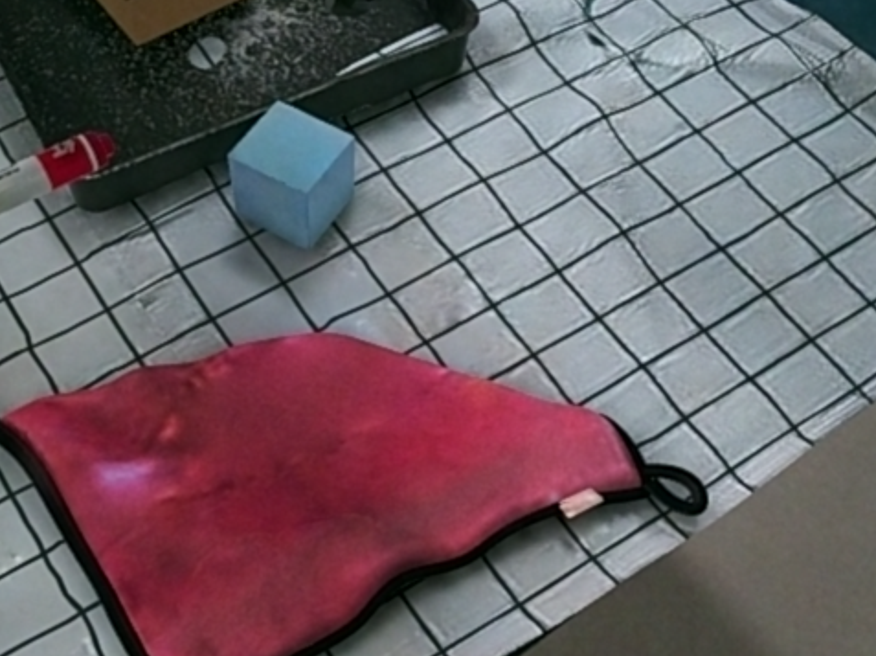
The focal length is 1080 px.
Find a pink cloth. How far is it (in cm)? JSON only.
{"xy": [318, 440], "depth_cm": 57.3}
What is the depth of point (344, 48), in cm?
70.2
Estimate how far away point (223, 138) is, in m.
0.642
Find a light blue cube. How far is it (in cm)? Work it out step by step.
Position in the image: (298, 175)
Endpoints: (264, 227), (318, 119)
Apparent size = √((318 − 264)² + (227 − 119)²) = 121 px
Actual size ≈ 6.9 cm
Depth = focal length × actual size / apparent size = 1080 × 6.9 / 121 = 61.6 cm
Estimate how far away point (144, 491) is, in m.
0.558
